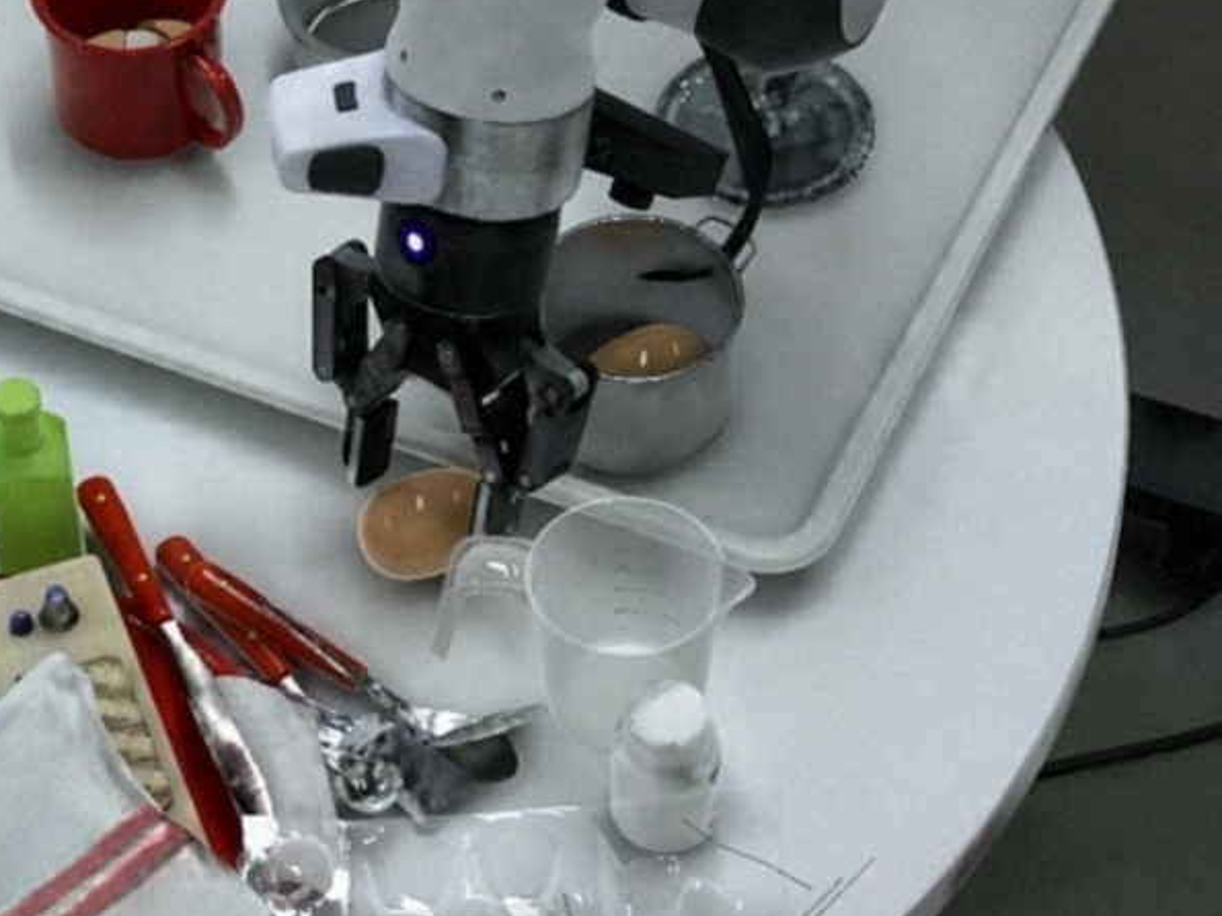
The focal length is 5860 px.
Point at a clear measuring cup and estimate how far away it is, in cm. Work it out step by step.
Position in the image: (584, 584)
Edge pixels: (484, 536), (708, 675)
Size in the image = sqrt((708 - 484)**2 + (675 - 536)**2) = 264 px
Real size ~ 10.9 cm
Depth = focal length * real size / size in the image = 5860 * 10.9 / 264 = 241.9 cm
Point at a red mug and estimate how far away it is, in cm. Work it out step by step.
Position in the image: (177, 79)
Edge pixels: (47, 49), (221, 21)
Size in the image = sqrt((221 - 47)**2 + (49 - 21)**2) = 176 px
Real size ~ 8.0 cm
Depth = focal length * real size / size in the image = 5860 * 8.0 / 176 = 266.4 cm
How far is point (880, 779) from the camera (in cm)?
244.8
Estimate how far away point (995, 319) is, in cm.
260.9
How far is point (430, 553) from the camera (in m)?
2.501
